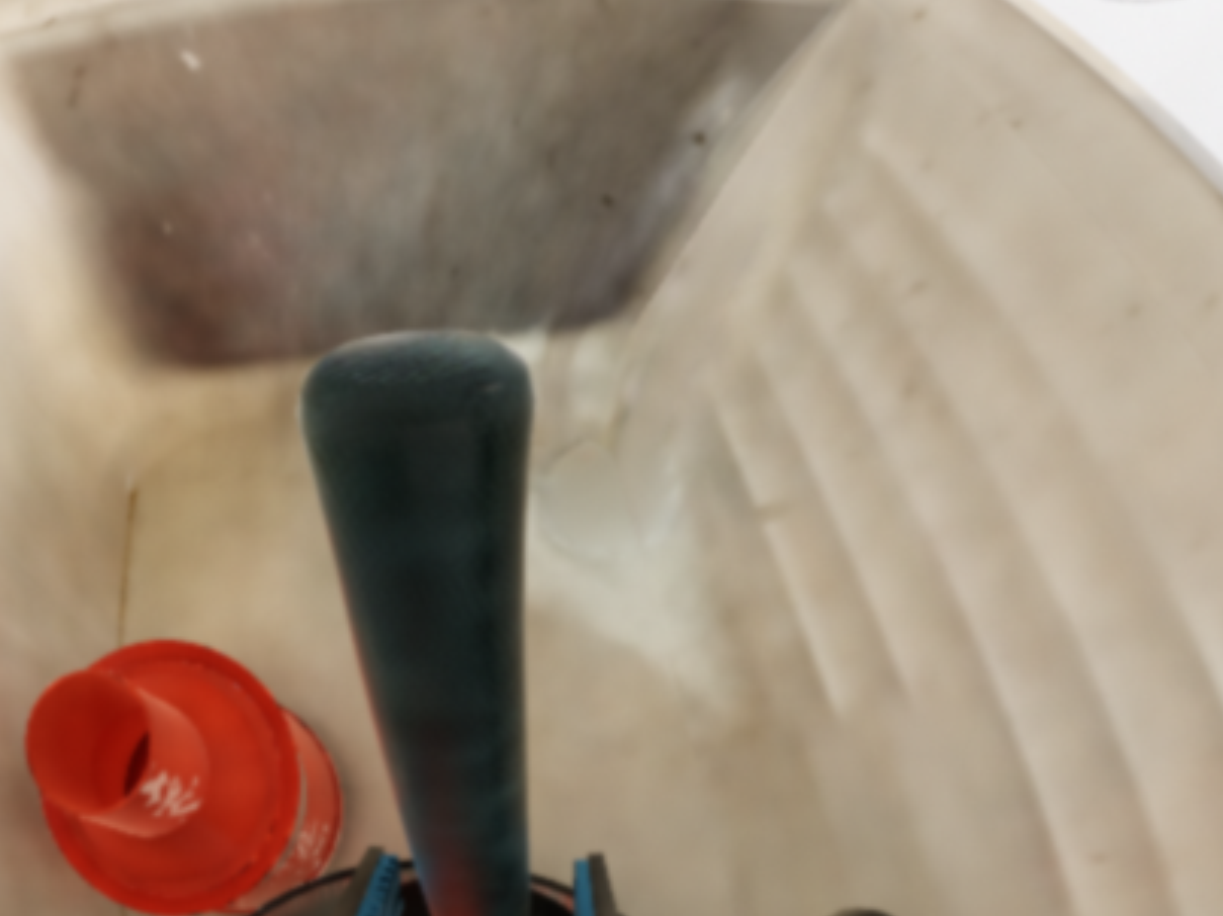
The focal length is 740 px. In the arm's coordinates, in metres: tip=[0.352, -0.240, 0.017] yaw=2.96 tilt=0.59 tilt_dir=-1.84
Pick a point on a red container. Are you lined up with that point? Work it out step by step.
Red container: at (186, 793)
Where the gripper would land: (485, 883)
Gap right in the picture ≈ -0.094 m
Gap up in the picture ≈ 0.017 m
Picture right, in the arm's axes = (cos(yaw), sin(yaw)) = (cos(2.96), sin(2.96)) = (-0.984, 0.181)
Picture up, in the arm's axes = (-sin(yaw), cos(yaw)) = (-0.181, -0.984)
Move = gap right × picture right + gap up × picture up = -0.094 × (-0.984, 0.181) + 0.017 × (-0.181, -0.984) = (0.089, -0.034) m
Target = tip + move = (0.352, -0.240) + (0.089, -0.034) = (0.441, -0.274) m
Length of the move = √(0.089² + (-0.034)²) = 0.095 m
Lined up (within 0.02 m)? 0.095 ≥ 0.02, so no
